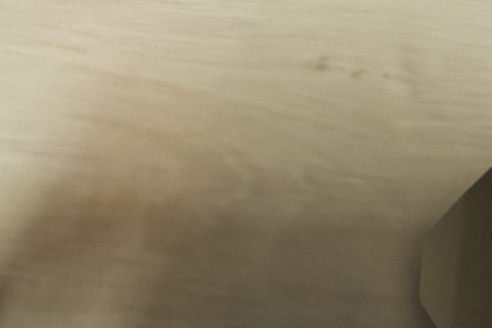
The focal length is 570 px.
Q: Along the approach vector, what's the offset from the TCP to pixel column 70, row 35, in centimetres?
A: 9.0 cm
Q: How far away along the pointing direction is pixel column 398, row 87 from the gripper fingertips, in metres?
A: 0.066 m
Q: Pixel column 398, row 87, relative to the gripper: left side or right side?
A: right
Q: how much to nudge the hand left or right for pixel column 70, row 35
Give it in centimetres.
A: 4.3 cm to the left
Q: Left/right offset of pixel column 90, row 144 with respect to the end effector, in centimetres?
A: 2.8 cm to the left
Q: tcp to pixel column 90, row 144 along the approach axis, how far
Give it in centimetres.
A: 4.5 cm
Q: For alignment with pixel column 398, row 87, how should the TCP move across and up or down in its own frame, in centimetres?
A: 5.2 cm to the right, 1.9 cm up
